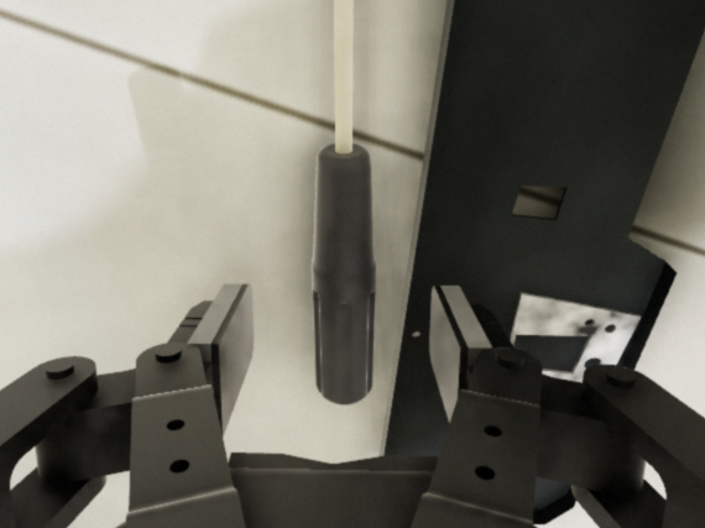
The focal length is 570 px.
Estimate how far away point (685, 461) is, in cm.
8.1
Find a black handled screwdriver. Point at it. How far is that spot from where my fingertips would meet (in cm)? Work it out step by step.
Where the fingertips would meet: pixel (340, 324), depth: about 15.1 cm
Black handled screwdriver: pixel (351, 236), depth: about 14.2 cm
Forward = object depth - fingertip depth = 14.2 - 15.1 = -0.9 cm
Right of the fingertips: about 0.3 cm
Down from the fingertips: about -2.4 cm
Distance = sqrt(forward^2 + right^2 + down^2) = sqrt((-0.9)^2 + 0.3^2 + (-2.4)^2) = 2.6 cm
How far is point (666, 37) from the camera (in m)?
0.137
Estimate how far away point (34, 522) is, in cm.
9.4
